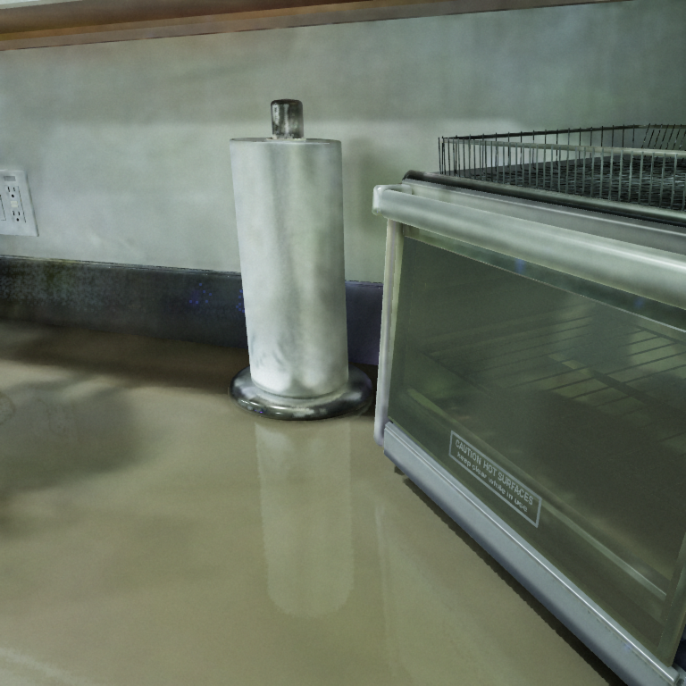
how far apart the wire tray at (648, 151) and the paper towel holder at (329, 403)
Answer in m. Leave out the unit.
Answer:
0.474
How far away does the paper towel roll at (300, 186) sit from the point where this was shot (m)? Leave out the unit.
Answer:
0.644
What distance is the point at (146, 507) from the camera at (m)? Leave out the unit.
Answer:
0.574
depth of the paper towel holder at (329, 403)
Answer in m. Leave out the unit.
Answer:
0.728
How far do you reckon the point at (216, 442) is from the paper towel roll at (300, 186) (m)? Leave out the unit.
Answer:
0.287
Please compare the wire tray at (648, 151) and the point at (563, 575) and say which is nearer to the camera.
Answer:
wire tray at (648, 151)
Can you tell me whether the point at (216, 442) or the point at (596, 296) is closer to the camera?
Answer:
point at (596, 296)
